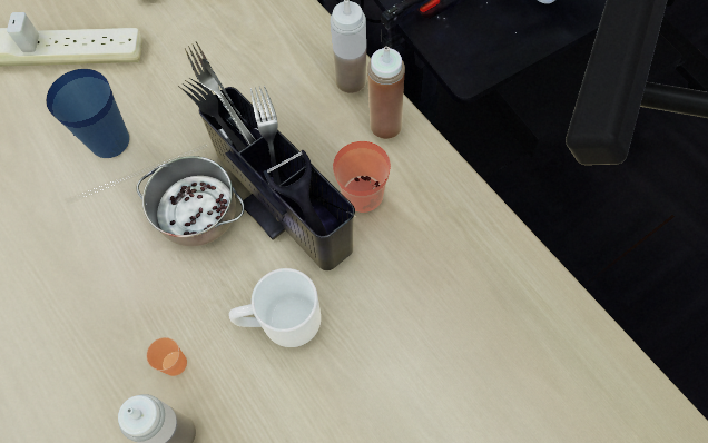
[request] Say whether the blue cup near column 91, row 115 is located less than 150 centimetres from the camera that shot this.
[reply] Yes.
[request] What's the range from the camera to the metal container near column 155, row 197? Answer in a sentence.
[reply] The metal container near column 155, row 197 sits 94.9 centimetres from the camera.
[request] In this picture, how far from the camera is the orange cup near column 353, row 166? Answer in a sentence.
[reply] From the lens, the orange cup near column 353, row 166 is about 94.8 centimetres away.
